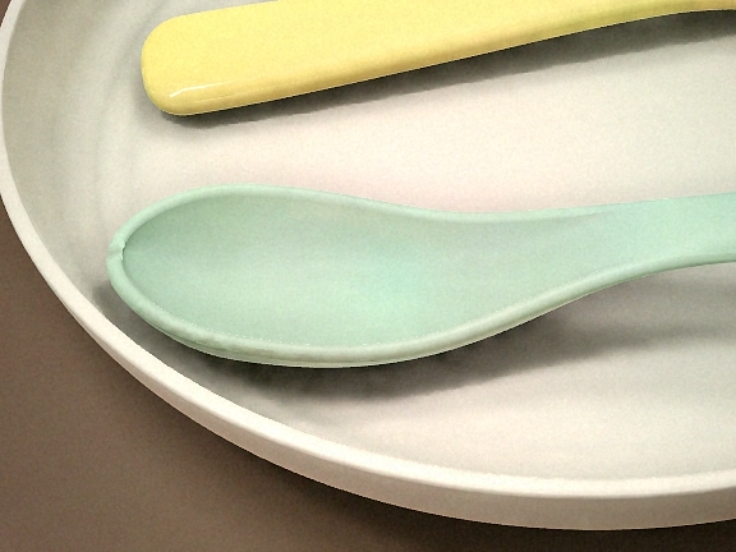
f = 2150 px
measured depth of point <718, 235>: 31.4 centimeters
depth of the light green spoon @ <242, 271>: 33.9 centimeters
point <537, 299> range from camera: 31.7 centimeters
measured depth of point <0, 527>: 32.2 centimeters
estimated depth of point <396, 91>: 37.5 centimeters
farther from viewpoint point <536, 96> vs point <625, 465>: Point <536, 96>
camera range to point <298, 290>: 33.7 centimeters
